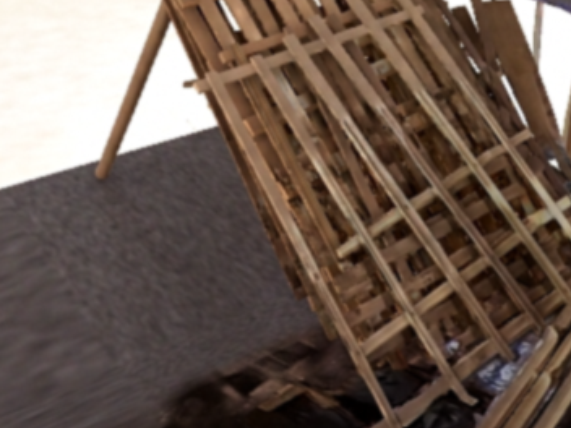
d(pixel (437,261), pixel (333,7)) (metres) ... 0.43
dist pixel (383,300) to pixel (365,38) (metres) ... 0.43
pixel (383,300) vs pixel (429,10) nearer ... pixel (383,300)
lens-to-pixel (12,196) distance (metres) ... 1.63
